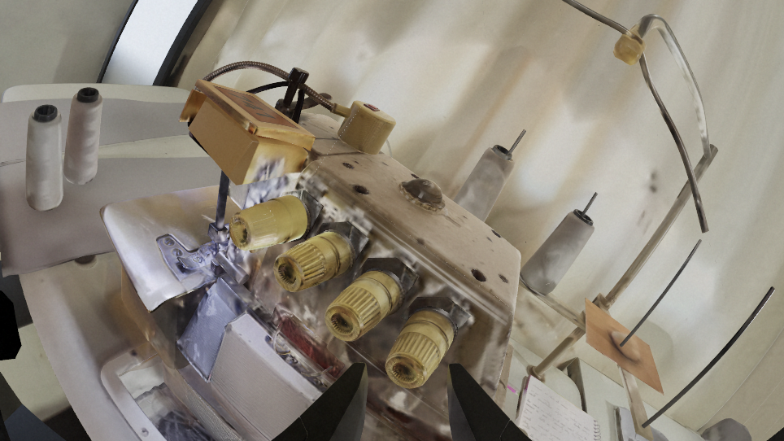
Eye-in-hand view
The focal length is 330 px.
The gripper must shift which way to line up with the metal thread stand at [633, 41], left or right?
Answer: Right.
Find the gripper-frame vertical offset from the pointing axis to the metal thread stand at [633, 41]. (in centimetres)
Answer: 14.6 cm up.
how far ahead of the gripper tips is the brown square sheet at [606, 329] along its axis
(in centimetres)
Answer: Approximately 19.1 cm.
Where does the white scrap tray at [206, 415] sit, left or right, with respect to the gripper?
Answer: Left.
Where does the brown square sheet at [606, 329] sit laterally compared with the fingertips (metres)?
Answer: 0.222 m to the right.
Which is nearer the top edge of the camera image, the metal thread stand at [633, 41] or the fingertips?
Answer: The metal thread stand at [633, 41].
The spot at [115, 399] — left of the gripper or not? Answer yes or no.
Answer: Yes.
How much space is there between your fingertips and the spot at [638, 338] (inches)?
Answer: Approximately 15.2 in.
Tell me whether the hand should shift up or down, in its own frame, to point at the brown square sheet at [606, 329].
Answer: Down.
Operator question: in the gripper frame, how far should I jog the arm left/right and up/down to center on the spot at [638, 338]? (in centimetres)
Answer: 28.9 cm to the right; 16.1 cm down.
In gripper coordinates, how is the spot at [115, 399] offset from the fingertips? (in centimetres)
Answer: 22.0 cm to the left; 8.8 cm down; 1.7 cm forward.
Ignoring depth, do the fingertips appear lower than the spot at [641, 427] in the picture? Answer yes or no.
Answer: No.
